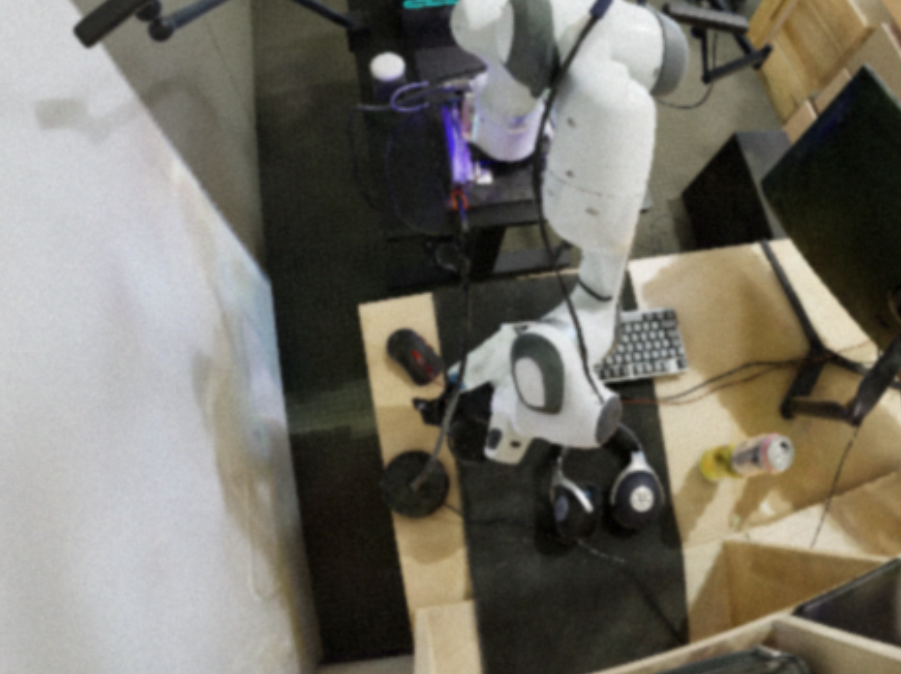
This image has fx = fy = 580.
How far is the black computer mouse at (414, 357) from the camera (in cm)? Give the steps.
True span ~ 11.5 cm
Endpoints: (392, 333), (435, 379)
Apparent span = sqrt((435 - 392)**2 + (379 - 333)**2) = 63 px
Depth = focal length * true span / apparent span = 580 * 11.5 / 63 = 105.9 cm
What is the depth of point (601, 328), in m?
0.734
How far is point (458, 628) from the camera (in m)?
0.935
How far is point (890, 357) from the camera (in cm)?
70.4
